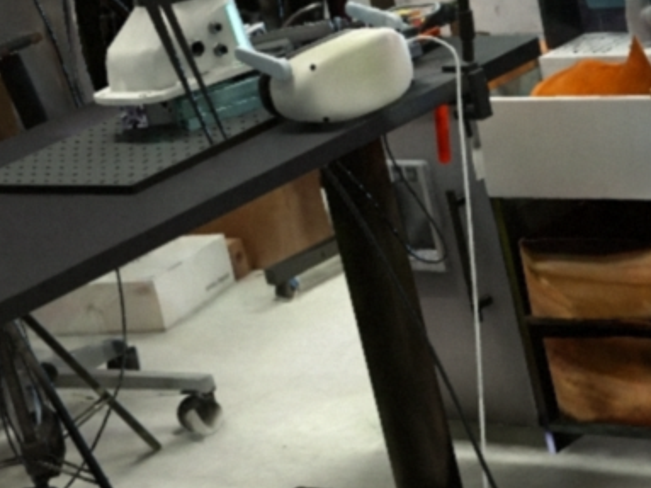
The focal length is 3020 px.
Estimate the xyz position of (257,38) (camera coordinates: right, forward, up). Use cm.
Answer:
(-9.1, 403.0, 27.4)

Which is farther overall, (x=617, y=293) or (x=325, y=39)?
(x=617, y=293)

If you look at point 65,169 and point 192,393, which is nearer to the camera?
point 65,169

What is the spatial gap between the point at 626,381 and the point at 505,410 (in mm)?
234

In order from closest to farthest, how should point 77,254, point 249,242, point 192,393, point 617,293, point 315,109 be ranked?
point 77,254, point 315,109, point 617,293, point 192,393, point 249,242

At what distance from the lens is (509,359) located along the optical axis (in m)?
4.502

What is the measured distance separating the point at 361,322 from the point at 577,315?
358mm

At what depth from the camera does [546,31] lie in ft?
14.706

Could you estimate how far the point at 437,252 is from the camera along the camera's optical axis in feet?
14.785

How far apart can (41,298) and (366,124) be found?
0.563 meters

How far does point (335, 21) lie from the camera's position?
13.116 ft

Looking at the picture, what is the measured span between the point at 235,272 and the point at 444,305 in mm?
1288

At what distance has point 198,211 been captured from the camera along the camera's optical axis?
11.603ft

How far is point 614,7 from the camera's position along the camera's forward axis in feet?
14.707

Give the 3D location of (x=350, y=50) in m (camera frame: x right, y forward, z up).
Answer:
(0.032, 3.739, 0.240)

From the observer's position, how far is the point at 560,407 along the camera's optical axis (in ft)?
14.713

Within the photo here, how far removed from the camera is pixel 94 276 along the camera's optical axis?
11.228 feet
